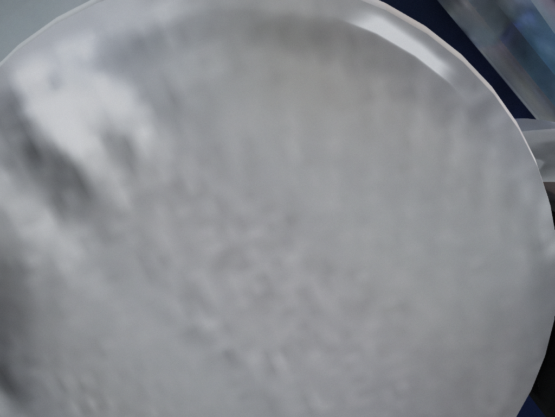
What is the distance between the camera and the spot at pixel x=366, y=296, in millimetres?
I'd estimate 61 mm.
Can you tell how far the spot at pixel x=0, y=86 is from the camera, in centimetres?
Somewhere near 5.3 cm.
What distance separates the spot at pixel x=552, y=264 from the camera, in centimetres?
I'd say 6.1 cm.
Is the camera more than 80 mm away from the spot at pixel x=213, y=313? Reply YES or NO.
NO.
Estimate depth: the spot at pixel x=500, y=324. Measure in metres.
Depth: 0.062 m.
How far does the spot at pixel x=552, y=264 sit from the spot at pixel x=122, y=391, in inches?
Roughly 1.9 in in a straight line.
